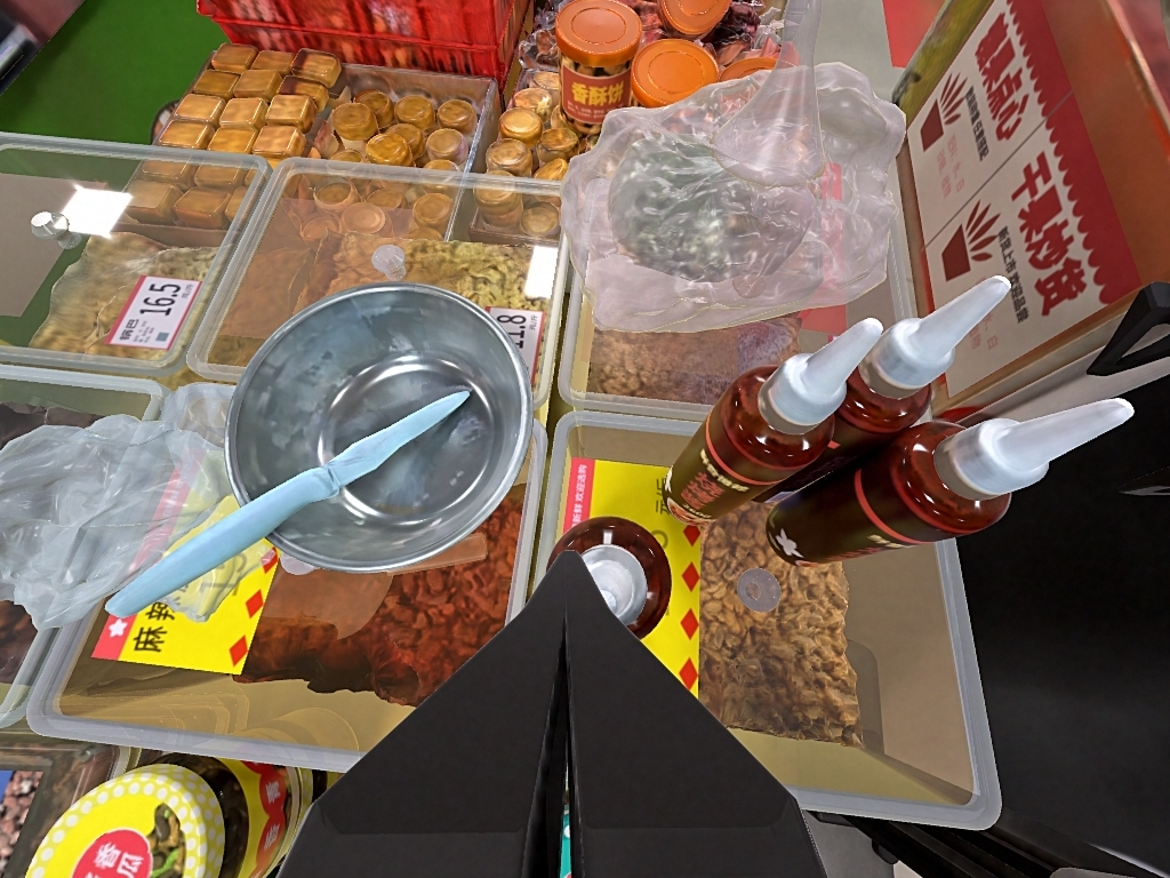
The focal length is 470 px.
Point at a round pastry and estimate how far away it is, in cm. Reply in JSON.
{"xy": [503, 157], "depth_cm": 56.7}
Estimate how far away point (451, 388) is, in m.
0.366
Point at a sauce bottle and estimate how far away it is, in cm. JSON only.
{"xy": [842, 520], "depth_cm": 24.1}
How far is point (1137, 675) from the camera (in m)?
0.822
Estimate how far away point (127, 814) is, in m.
0.265
